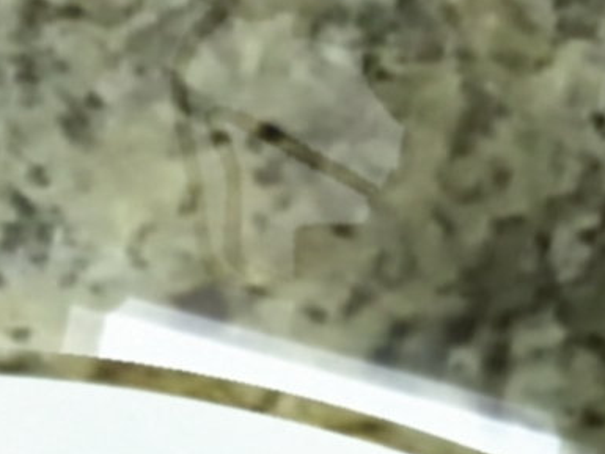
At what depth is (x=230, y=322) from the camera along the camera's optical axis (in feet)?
0.675

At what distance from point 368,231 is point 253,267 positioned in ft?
0.063

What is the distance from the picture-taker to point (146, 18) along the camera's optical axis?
0.651 ft

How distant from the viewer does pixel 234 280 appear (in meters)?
0.204

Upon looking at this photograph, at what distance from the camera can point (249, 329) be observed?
20.6 centimetres

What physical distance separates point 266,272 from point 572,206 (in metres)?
0.049

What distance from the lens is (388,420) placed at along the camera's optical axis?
206 mm

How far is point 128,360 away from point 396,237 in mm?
48

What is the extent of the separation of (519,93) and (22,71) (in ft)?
0.252

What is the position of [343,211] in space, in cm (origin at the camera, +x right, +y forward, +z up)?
(0.7, 20.1, 0.2)

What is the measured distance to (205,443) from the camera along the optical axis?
0.292 m

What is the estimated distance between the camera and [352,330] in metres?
0.204

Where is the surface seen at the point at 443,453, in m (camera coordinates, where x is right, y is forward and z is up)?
(0.023, 0.207, -0.037)

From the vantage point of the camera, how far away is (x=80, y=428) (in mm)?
295

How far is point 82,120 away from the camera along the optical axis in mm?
202

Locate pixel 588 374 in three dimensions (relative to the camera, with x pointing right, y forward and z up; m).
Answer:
(0.046, 0.202, -0.024)

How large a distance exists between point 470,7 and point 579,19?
0.054ft
